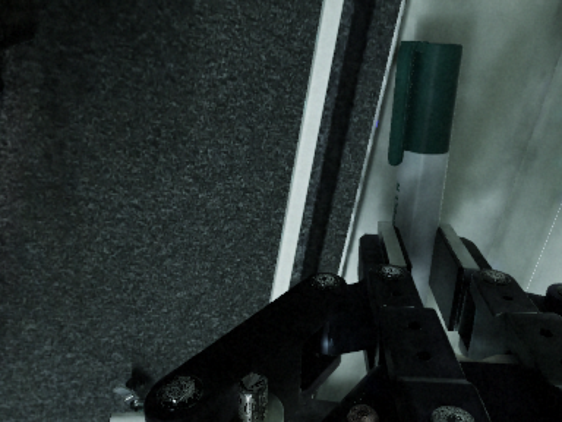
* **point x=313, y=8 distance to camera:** 75.5 centimetres
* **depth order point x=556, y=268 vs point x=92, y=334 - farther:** Point x=92, y=334
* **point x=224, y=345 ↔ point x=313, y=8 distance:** 77.0 centimetres
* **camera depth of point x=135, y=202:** 84.2 centimetres
